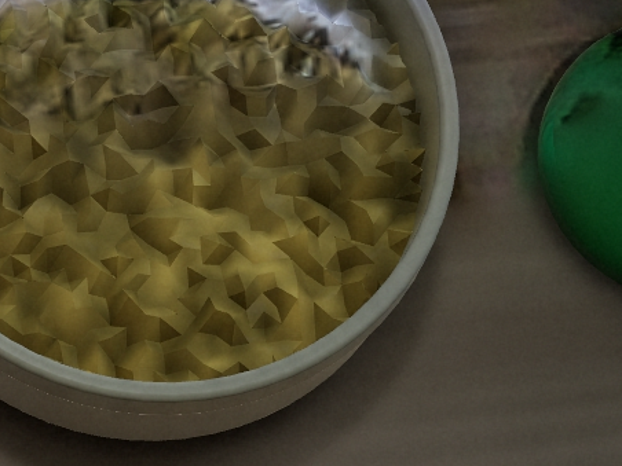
1. Distance of the cream tub located at (215, 233) from camera < 0.2 meters? Format: JSON
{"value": false}
2. Depth reading at the spot at (346, 209), in metres? Format: JSON
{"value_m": 0.386}
3. Need depth of the spot at (469, 169) from the camera. (in metres) Format: JSON
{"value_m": 0.405}
